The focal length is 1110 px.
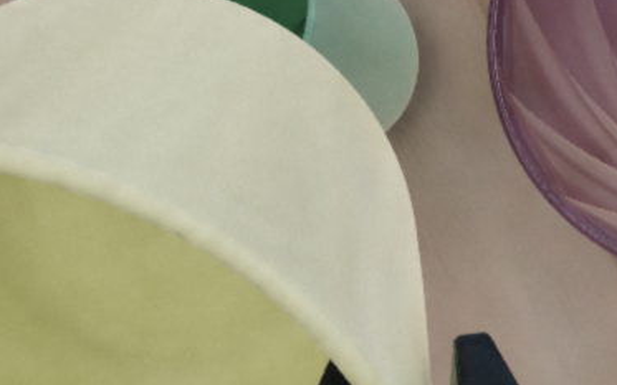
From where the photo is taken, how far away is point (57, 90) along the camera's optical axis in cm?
9.9

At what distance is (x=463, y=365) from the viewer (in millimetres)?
108

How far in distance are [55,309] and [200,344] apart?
0.080 feet

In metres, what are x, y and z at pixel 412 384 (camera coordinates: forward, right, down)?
(0.101, 0.009, 0.017)

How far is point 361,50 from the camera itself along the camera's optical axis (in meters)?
0.29

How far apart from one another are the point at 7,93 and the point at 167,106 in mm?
14

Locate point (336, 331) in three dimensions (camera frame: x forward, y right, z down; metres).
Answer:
(0.085, 0.002, 0.011)

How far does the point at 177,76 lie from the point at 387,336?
0.112 feet

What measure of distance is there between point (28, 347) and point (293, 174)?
9.5 cm

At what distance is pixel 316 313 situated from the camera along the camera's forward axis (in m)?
0.09

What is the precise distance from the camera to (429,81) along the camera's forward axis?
37.2cm

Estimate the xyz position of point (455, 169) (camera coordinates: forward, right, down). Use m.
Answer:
(0.367, 0.049, -0.008)

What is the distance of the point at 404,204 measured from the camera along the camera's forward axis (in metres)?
0.14

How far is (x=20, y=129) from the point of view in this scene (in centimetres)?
8.6

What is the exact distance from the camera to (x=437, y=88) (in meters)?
0.37

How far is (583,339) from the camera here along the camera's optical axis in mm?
349
